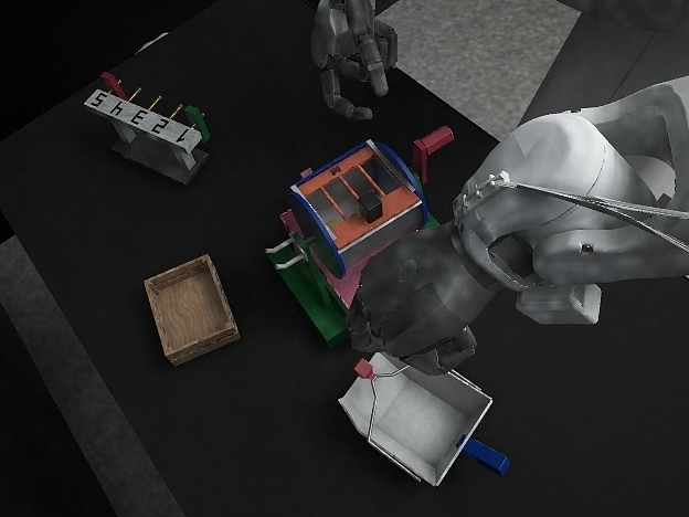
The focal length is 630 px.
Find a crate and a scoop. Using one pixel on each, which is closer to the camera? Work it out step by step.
Crate: at (188, 315), depth ~ 79.8 cm
Scoop: at (406, 415), depth ~ 68.8 cm
Comparison: 68.8 < 79.8
Closer: scoop
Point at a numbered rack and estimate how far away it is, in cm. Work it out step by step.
Position in the image: (172, 154)
Edge pixels: (87, 100), (209, 157)
Apparent size = sqrt((209 - 87)**2 + (157 - 100)**2) = 135 px
True size ~ 19.4 cm
Depth = focal length * true size / apparent size = 630 * 19.4 / 135 = 90.5 cm
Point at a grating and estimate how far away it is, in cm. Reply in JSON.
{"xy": [400, 199], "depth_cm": 64.6}
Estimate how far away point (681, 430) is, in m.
0.633
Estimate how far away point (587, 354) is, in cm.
68.7
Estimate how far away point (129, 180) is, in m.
0.937
